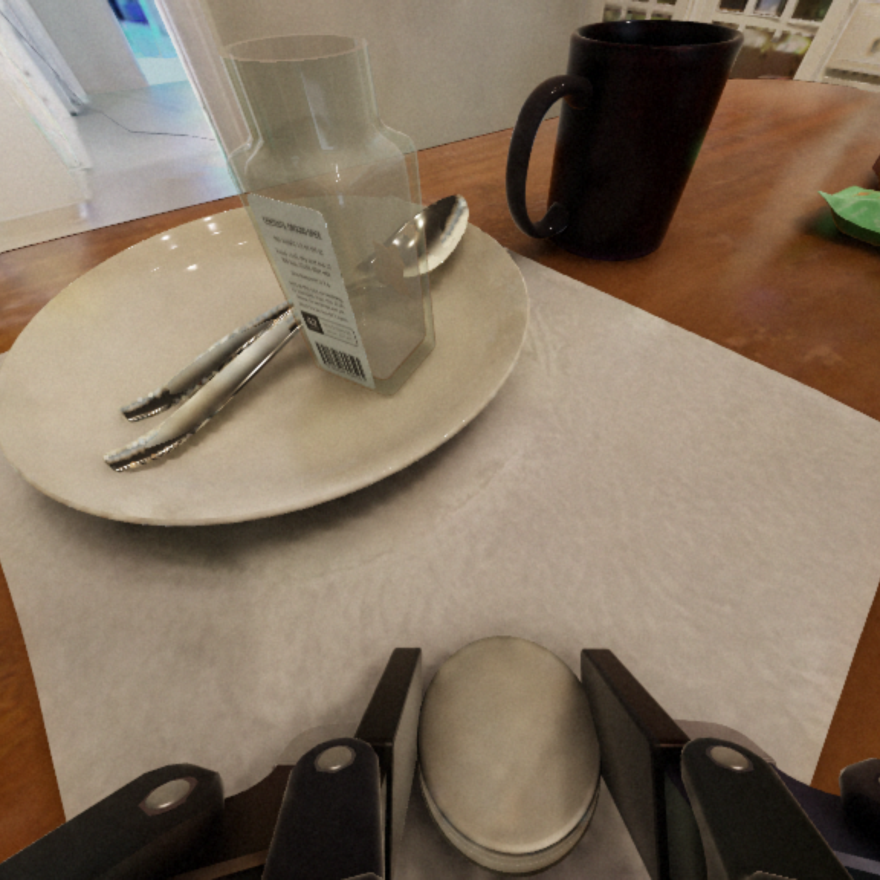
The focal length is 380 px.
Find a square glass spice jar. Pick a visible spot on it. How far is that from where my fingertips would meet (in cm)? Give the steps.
Where the fingertips would meet: pixel (502, 688), depth ≈ 9.6 cm
Square glass spice jar: pixel (298, 171), depth ≈ 10.1 cm
Forward = object depth − fingertip depth = 10.1 − 9.6 = 0.5 cm
Right of the fingertips ≈ -5.4 cm
Down from the fingertips ≈ -13.5 cm
Straight-line distance = √(forward² + right² + down²) = √(0.5² + (-5.4)² + (-13.5)²) = 14.5 cm
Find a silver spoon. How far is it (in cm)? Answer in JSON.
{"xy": [153, 439], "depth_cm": 14.3}
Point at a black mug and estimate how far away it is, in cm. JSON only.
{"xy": [602, 188], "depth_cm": 21.0}
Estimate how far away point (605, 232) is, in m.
0.226
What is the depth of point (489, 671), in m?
0.096
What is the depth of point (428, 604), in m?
0.122
